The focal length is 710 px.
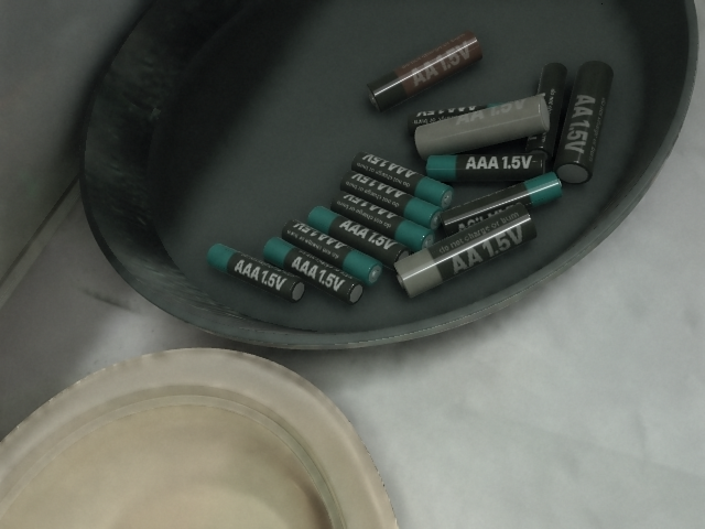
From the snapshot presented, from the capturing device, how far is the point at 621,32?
294mm

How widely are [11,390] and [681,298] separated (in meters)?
0.263

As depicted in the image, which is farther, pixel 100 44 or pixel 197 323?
pixel 100 44

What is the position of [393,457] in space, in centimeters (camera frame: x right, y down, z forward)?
(1.4, 6.4, 23.3)

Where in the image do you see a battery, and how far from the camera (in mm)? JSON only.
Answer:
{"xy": [305, 236], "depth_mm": 274}

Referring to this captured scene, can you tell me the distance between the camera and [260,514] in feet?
0.768

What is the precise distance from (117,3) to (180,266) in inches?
5.63

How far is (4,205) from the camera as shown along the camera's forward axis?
1.040 ft

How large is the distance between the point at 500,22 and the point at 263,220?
140 millimetres

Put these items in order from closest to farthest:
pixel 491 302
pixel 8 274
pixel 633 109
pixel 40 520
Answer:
pixel 491 302 → pixel 40 520 → pixel 633 109 → pixel 8 274

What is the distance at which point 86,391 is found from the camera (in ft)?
0.786

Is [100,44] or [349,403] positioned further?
[100,44]

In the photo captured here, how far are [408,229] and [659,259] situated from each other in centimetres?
8.7

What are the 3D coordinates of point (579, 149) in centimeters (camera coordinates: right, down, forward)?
(8.1, -4.1, 25.3)

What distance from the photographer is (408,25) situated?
33.5 cm

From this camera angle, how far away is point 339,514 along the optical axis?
0.194 metres

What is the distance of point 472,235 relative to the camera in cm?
24.7

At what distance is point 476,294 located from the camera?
0.253 metres
